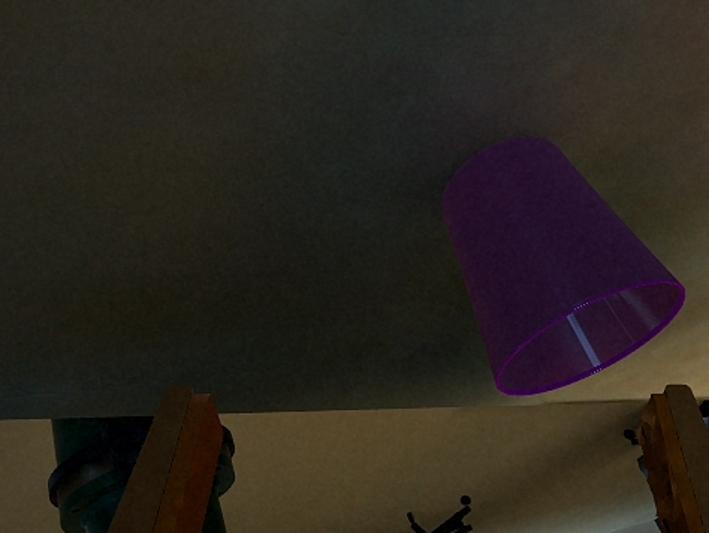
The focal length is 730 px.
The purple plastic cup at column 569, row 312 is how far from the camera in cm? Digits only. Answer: 23.7
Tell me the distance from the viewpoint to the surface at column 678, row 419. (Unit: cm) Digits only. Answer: 11.3
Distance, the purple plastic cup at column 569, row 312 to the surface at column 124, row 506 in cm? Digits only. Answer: 16.5
